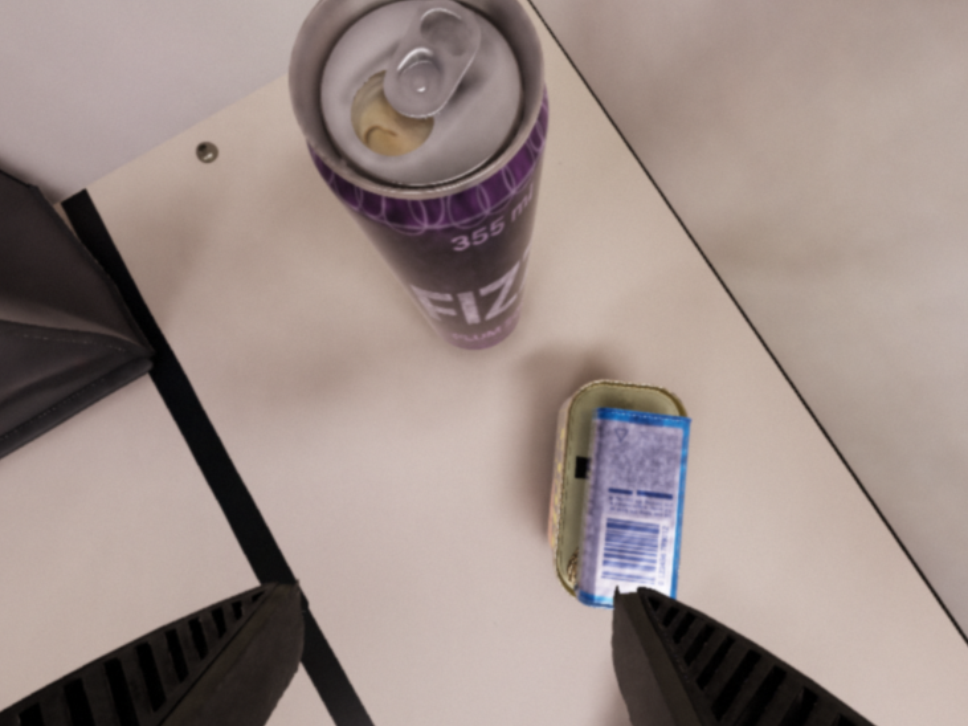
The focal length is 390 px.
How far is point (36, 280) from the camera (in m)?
0.21
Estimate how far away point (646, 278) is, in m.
0.24
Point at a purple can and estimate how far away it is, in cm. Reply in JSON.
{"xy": [440, 133], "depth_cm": 8.3}
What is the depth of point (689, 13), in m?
0.17
